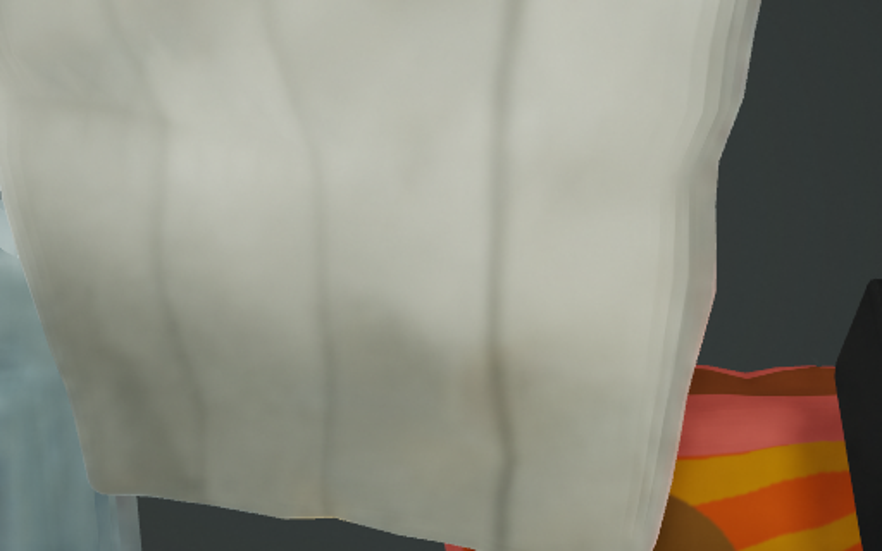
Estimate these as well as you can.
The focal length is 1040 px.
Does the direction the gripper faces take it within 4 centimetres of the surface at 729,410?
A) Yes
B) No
B
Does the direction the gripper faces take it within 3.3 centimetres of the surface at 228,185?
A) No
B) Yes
B
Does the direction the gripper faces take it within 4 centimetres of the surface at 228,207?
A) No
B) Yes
B
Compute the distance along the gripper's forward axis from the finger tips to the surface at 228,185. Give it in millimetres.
22 millimetres.
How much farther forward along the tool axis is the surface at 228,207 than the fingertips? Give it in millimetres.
22 millimetres.
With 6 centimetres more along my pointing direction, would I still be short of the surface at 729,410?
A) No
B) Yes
A
